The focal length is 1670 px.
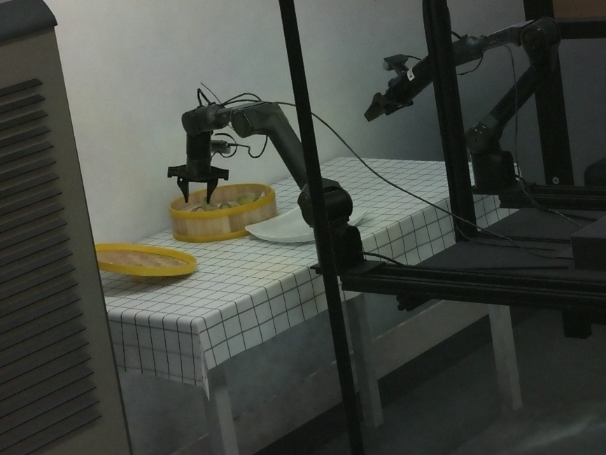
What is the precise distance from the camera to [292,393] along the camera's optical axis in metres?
4.469

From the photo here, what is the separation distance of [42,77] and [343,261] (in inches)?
29.39

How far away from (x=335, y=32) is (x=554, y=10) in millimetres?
719

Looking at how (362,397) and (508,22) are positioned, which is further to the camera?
(508,22)

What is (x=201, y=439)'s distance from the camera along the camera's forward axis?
13.794 feet

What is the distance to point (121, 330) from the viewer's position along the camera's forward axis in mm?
3468

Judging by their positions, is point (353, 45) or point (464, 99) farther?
point (464, 99)

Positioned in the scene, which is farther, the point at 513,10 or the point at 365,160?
the point at 513,10

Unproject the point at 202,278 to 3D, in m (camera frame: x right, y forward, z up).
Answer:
(-0.218, 3.618, -0.110)

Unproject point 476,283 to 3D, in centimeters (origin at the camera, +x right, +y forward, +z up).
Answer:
(33.7, 324.8, -10.9)

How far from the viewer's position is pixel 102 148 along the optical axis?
3917 millimetres

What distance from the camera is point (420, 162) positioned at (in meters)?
4.361

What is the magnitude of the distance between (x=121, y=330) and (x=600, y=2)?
77.64 inches

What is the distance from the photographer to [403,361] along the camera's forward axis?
4840 mm

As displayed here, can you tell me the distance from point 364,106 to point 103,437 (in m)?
1.677

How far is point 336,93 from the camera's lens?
14.986 feet

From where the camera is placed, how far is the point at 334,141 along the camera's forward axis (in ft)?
15.003
